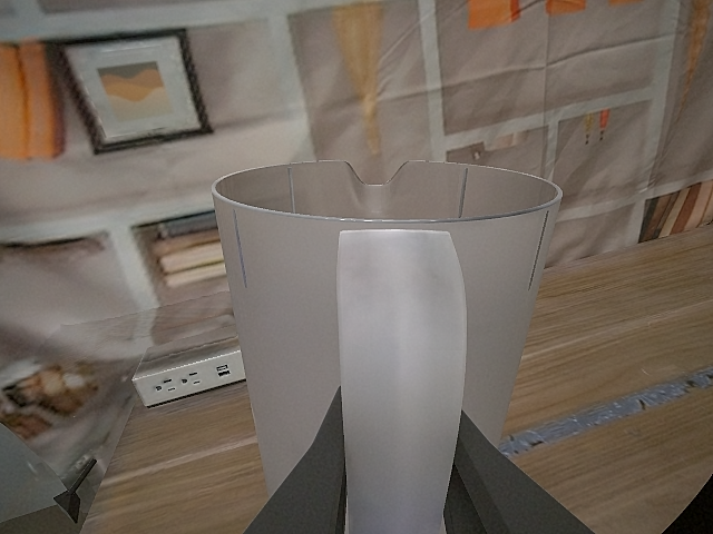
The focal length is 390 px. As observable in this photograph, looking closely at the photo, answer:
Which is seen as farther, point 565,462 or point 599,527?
point 565,462

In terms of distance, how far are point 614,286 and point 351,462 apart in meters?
0.578

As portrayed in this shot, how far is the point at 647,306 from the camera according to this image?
499 millimetres

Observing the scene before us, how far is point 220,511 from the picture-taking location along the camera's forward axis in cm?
33.9

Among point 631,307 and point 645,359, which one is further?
point 631,307

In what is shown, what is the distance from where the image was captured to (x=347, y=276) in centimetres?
10.4

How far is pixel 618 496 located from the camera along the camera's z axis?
0.974 ft

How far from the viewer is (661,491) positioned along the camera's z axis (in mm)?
296

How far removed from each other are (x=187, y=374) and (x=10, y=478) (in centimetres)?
143.6

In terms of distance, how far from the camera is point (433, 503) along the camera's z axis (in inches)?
4.28

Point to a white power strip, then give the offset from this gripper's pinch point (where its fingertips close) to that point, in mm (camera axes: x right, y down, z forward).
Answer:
(199,369), offset (-199, 79, 338)

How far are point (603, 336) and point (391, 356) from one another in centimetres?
46.6

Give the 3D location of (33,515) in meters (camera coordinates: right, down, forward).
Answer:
(-1.138, 0.878, 1.387)

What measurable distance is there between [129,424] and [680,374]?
0.594 meters

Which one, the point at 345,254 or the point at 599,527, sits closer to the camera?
the point at 345,254

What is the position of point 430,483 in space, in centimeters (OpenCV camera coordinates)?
(2.0, 5.8, 10.5)

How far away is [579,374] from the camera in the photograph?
414 millimetres

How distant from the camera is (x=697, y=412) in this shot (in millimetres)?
351
